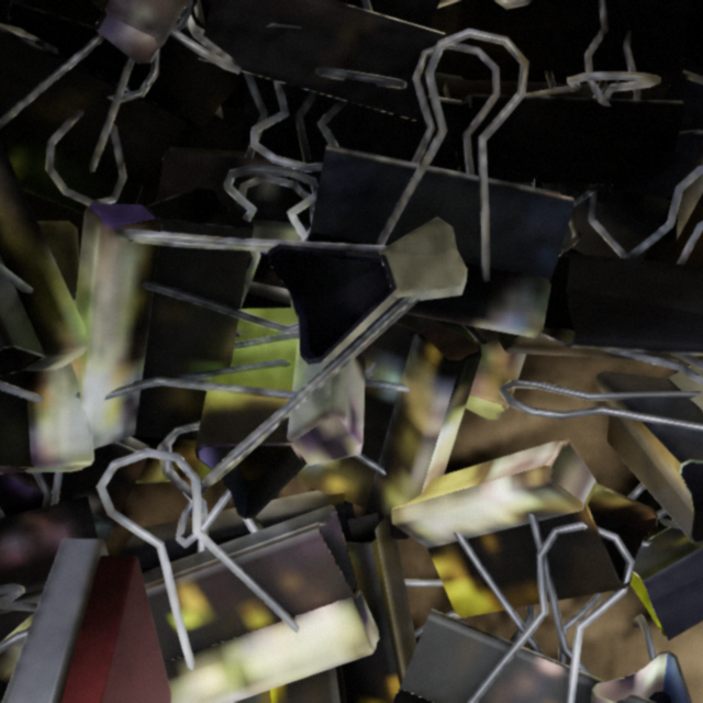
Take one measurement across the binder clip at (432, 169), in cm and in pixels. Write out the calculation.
Real size ≈ 4.1 cm
Opposite edges: (325, 148), (573, 198)
Size in pixels = √((573 − 325)² + (198 − 148)²) = 253 px
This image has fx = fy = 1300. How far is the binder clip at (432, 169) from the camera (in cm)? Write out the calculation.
Depth = focal length × real size / size in pixels = 1300 × 4.1 / 253 = 21.1 cm
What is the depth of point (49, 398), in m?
0.213
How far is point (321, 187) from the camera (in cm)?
21.0
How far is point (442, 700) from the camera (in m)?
0.221
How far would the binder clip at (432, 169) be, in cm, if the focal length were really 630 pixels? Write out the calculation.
Depth = focal length × real size / size in pixels = 630 × 4.1 / 253 = 10.2 cm
